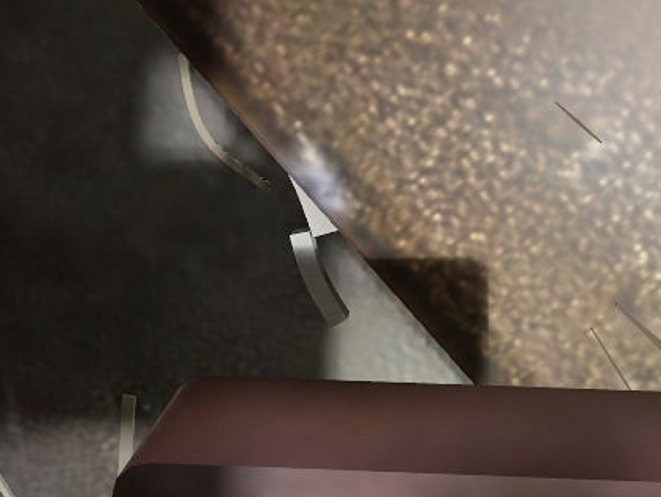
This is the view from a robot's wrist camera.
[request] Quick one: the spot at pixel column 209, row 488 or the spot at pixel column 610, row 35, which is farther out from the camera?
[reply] spot at pixel column 610, row 35
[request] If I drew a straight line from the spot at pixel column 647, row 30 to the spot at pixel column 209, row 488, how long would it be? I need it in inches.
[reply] 3.5
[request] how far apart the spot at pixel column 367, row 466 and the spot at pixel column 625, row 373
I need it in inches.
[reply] 2.9
